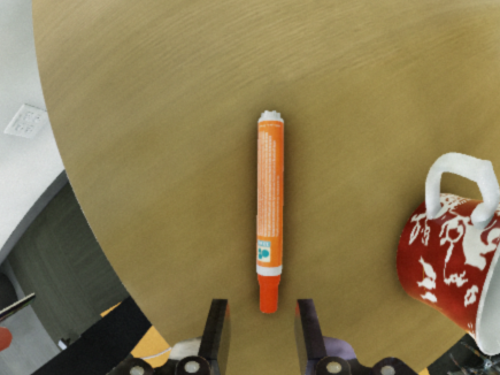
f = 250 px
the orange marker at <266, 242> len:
10.3cm
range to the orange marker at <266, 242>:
14.9cm
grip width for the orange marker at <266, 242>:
1.5cm
